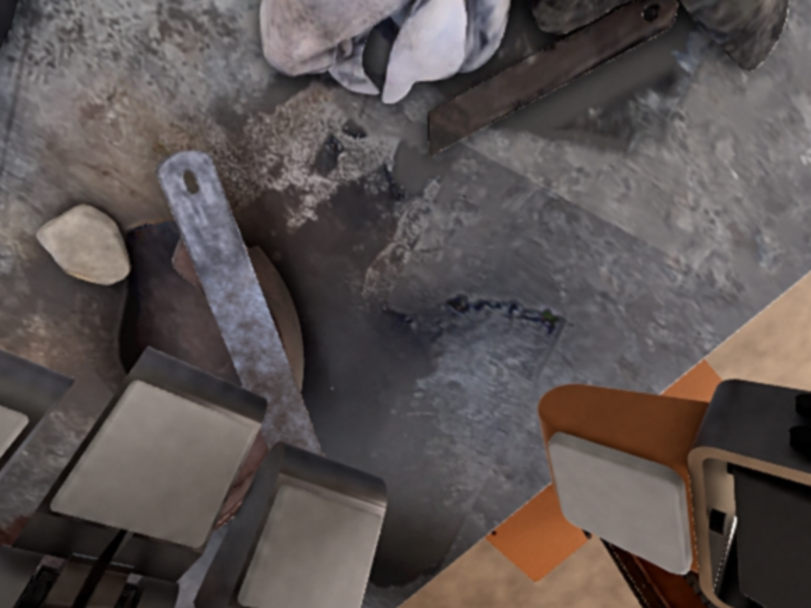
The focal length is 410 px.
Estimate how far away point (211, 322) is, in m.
0.252
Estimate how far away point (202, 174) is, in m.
0.196
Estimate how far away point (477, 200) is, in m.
0.247
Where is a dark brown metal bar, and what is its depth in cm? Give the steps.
Location: (485, 108)
Edge pixels: (427, 135), (677, 1)
Size in the image = sqrt((677 - 427)^2 + (135 - 1)^2) = 284 px
Physical size: about 15.4 cm
Depth = focal length * physical size / size in the image = 410 * 15.4 / 284 = 22.2 cm
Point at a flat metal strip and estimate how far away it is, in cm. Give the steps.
Location: (253, 326)
Edge pixels: (215, 318), (264, 298)
Size in the image = sqrt((264 - 215)^2 + (318 - 298)^2) = 53 px
Physical size: about 2.7 cm
Depth = focal length * physical size / size in the image = 410 * 2.7 / 53 = 20.9 cm
